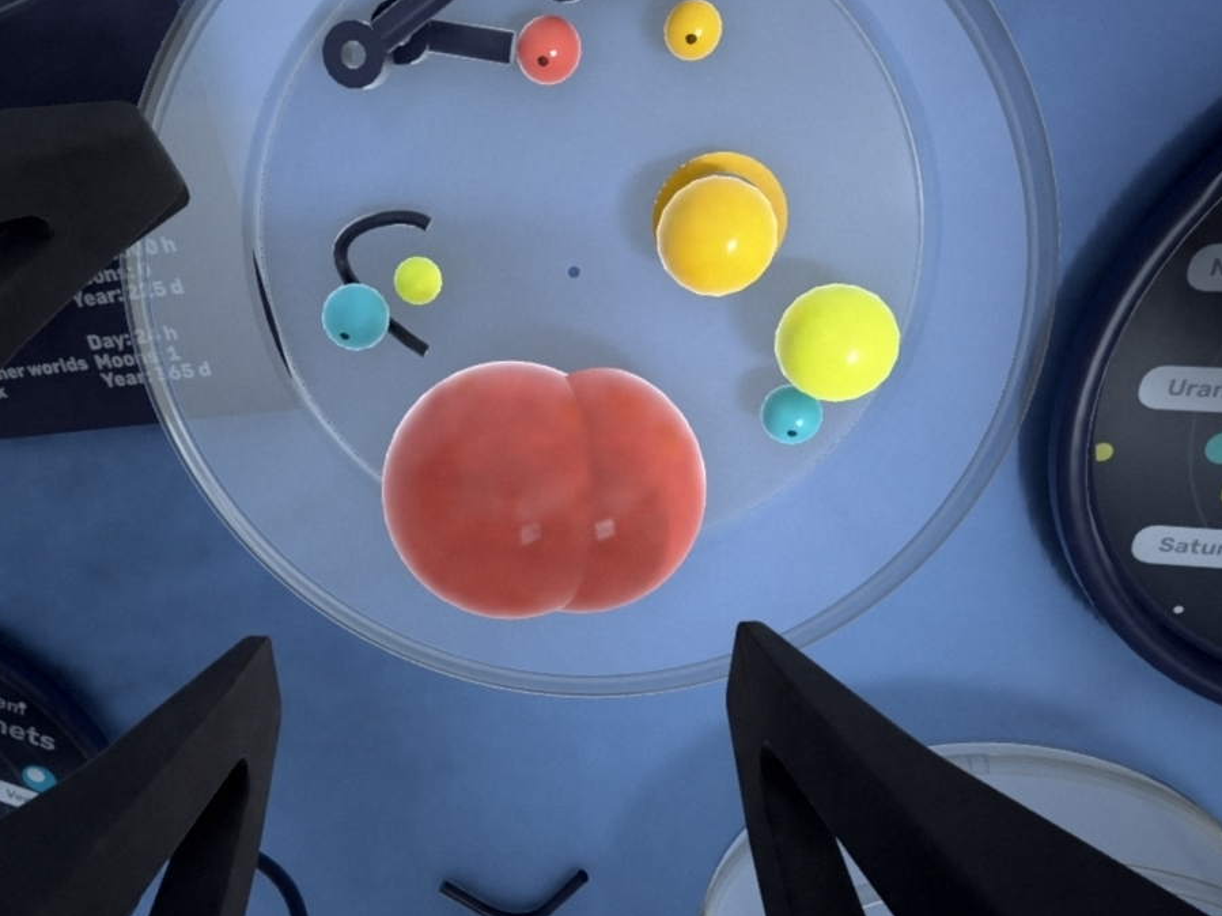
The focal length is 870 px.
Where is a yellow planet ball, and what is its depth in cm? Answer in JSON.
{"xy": [854, 348], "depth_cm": 12.8}
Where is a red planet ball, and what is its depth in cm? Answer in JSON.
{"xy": [617, 504], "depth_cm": 12.6}
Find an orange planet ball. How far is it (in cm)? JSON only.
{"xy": [723, 248], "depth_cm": 12.5}
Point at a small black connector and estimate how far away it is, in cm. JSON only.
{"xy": [495, 45], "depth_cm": 13.0}
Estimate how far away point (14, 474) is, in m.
0.185
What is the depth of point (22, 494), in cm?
18.7
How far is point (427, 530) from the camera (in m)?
0.127
